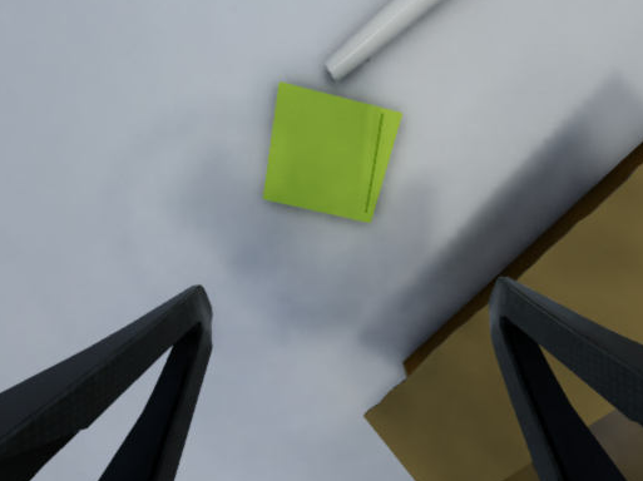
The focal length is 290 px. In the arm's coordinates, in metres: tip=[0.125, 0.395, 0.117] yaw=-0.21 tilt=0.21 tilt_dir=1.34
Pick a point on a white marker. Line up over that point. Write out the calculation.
White marker: at (374, 38)
Where the gripper would land: (341, 203)
Error right in the image ≈ 0.020 m
Error up in the image ≈ 0.094 m
Image right, in the arm's axes = (cos(yaw), sin(yaw)) = (cos(-0.21), sin(-0.21)) = (0.978, -0.208)
Image up, in the arm's axes = (-sin(yaw), cos(yaw)) = (0.208, 0.978)
Move = error right × image right + error up × image up = 0.020 × (0.978, -0.208) + 0.094 × (0.208, 0.978) = (0.039, 0.088) m
Goal = tip + move = (0.125, 0.395) + (0.039, 0.088) = (0.164, 0.483) m
Length of the move = √(0.039² + 0.088²) = 0.096 m
Lined up already (within 0.02 m)? 0.096 ≥ 0.02, so no
